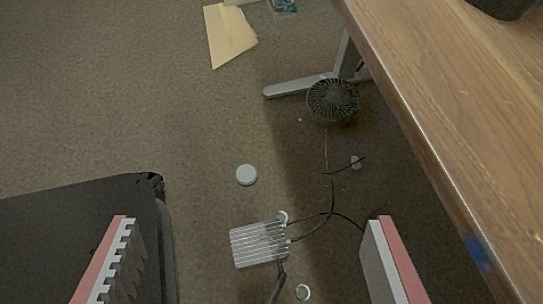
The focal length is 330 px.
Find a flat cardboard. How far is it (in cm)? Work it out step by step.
Location: (225, 21)
Edge pixels: (207, 39), (246, 20)
Size in pixels = √((246 - 207)² + (39 - 20)²) = 43 px
Actual size ≈ 22.6 cm
Distance = focal length · actual size / size in pixels = 330 · 22.6 / 43 = 173.4 cm
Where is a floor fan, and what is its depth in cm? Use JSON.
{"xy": [324, 97], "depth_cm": 128.0}
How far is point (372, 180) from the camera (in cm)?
116.9
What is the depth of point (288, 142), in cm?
125.7
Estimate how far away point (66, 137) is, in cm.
127.3
